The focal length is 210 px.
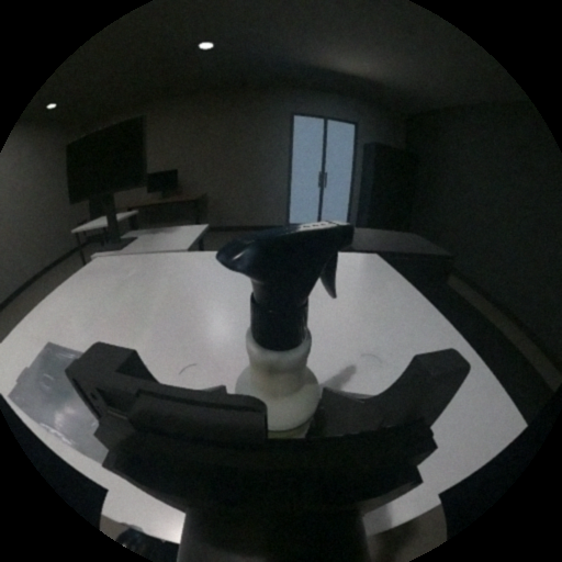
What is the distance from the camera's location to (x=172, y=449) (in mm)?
25

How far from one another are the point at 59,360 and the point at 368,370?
0.598 m

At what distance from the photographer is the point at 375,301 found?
1.634ft

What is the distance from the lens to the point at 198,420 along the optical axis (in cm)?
3.3

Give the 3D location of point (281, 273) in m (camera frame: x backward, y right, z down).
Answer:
(-0.090, 0.000, -0.003)

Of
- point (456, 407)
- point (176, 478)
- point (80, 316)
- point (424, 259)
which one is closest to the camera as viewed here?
point (176, 478)

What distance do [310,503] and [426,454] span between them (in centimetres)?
2.9

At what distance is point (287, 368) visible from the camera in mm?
113

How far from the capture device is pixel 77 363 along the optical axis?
0.121ft

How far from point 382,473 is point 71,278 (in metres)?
0.966

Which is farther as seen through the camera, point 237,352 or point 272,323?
point 237,352

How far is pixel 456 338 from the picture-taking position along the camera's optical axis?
1.180ft

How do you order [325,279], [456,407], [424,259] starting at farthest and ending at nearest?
[424,259] > [456,407] > [325,279]

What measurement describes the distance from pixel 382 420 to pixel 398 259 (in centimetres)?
118.2

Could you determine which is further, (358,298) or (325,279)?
(358,298)

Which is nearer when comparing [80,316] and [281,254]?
[281,254]

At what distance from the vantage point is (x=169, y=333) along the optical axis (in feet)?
1.209

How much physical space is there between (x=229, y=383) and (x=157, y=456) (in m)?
0.292

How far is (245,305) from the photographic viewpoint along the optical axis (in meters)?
0.467

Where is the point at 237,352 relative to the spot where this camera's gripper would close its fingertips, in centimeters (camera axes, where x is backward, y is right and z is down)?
(-19.5, -6.9, 3.7)

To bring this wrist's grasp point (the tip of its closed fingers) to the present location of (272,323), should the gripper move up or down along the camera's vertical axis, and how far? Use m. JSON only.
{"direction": "up", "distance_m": 0.064}

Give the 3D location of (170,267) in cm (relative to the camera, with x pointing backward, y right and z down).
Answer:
(-63.0, -36.0, -4.5)

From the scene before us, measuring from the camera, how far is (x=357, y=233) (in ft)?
4.362

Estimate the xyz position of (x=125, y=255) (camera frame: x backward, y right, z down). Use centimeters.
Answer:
(-72.6, -65.4, -10.9)

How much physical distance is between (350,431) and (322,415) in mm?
187

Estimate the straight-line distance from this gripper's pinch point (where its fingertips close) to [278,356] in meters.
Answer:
0.059

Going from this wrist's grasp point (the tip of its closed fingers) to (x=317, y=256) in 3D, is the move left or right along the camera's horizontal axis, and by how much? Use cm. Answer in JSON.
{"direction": "right", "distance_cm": 2.3}
